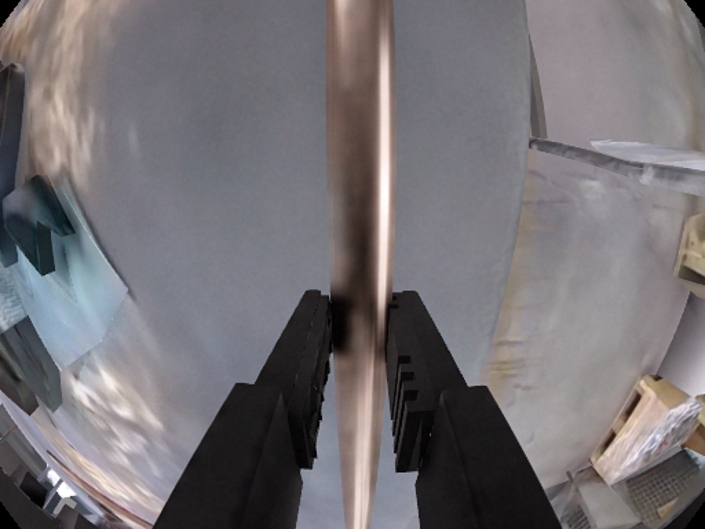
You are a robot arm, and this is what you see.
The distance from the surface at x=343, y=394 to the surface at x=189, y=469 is 5.4cm.
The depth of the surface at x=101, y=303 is 11.1cm.
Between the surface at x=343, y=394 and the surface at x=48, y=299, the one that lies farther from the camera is the surface at x=48, y=299.
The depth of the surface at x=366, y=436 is 7.3cm.
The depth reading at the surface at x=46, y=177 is 8.7cm.
